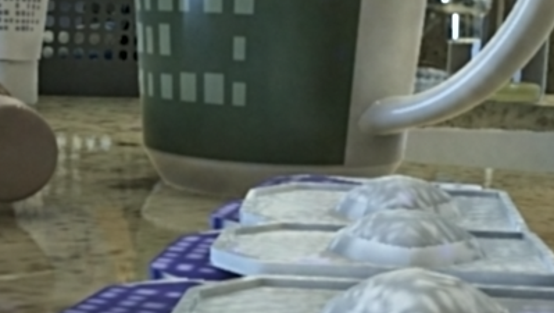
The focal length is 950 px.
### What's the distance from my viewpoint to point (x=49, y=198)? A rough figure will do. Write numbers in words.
twenty-three centimetres

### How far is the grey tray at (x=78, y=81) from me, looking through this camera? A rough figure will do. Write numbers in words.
fifty-three centimetres

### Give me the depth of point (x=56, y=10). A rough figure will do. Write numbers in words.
fifty-two centimetres

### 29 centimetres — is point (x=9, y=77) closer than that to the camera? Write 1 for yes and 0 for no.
0

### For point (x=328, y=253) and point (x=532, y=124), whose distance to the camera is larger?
point (x=532, y=124)

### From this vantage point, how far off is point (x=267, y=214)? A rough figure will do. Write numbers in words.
fifteen centimetres

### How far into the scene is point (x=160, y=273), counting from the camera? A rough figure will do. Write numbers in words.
thirteen centimetres

